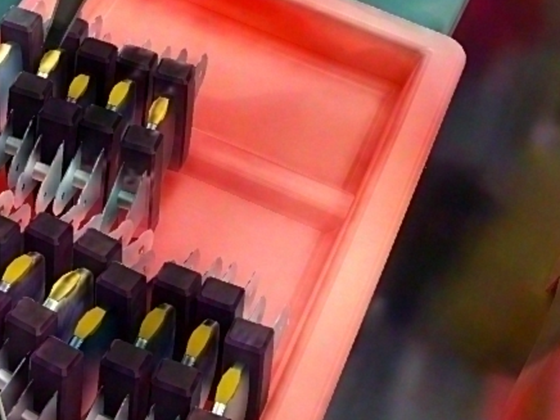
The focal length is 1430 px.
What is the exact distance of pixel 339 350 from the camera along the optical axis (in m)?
0.596

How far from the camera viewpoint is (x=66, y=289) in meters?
0.544

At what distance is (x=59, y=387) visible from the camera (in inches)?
20.39

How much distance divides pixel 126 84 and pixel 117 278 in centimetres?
11.9

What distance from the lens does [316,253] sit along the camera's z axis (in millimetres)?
671

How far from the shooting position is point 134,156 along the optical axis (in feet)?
1.984

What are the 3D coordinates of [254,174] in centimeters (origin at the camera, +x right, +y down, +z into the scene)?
(-1.2, -1.7, 68.7)

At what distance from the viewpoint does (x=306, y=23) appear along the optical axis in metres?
0.758

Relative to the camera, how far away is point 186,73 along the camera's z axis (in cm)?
63.2

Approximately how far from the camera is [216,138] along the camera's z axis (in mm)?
700

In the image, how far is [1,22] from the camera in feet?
2.077

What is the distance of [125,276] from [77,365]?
0.044 metres

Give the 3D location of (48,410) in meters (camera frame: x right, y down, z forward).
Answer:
(-0.084, 0.073, 0.517)

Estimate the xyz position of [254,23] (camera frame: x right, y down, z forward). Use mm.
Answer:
(-13, -100, 767)
